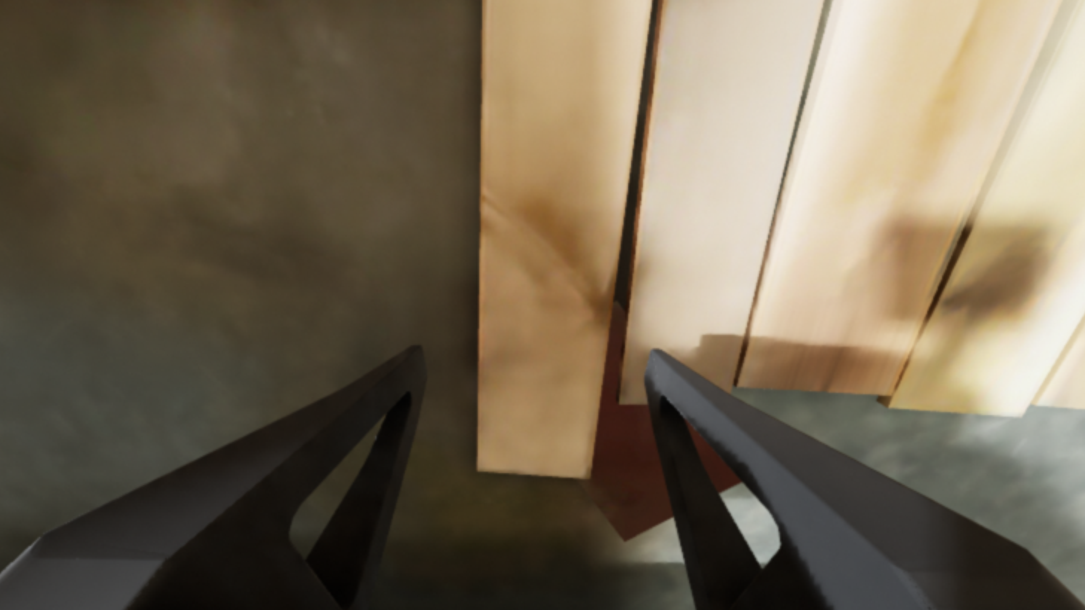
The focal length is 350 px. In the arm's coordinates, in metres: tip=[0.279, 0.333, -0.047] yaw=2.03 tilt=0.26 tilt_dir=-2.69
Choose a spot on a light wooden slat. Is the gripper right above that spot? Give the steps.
Light wooden slat: at (560, 6)
Where the gripper would land: (536, 327)
Offset right in the image ≈ 0.006 m
Offset up in the image ≈ 0.111 m
Image right, in the arm's axes = (cos(yaw), sin(yaw)) = (cos(2.03), sin(2.03)) = (-0.443, 0.896)
Image up, in the arm's axes = (-sin(yaw), cos(yaw)) = (-0.896, -0.443)
Move = offset right * image right + offset up * image up = 0.006 * (-0.443, 0.896) + 0.111 * (-0.896, -0.443) = (-0.102, -0.044) m
Goal = tip + move = (0.279, 0.333) + (-0.102, -0.044) = (0.177, 0.289) m
Distance to move = sqrt((-0.102)^2 + (-0.044)^2) = 0.111 m
Lined up (within 0.02 m)? 0.111 >= 0.02, so no
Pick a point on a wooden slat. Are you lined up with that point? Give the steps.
Wooden slat: at (733, 139)
Where the gripper would land: (536, 327)
Offset right in the image ≈ 0.068 m
Offset up in the image ≈ 0.072 m
Image right, in the arm's axes = (cos(yaw), sin(yaw)) = (cos(2.03), sin(2.03)) = (-0.443, 0.896)
Image up, in the arm's axes = (-sin(yaw), cos(yaw)) = (-0.896, -0.443)
Move = offset right * image right + offset up * image up = 0.068 * (-0.443, 0.896) + 0.072 * (-0.896, -0.443) = (-0.095, 0.029) m
Goal = tip + move = (0.279, 0.333) + (-0.095, 0.029) = (0.184, 0.362) m
Distance to move = sqrt((-0.095)^2 + 0.029^2) = 0.099 m
Lined up (within 0.02 m)? 0.099 >= 0.02, so no
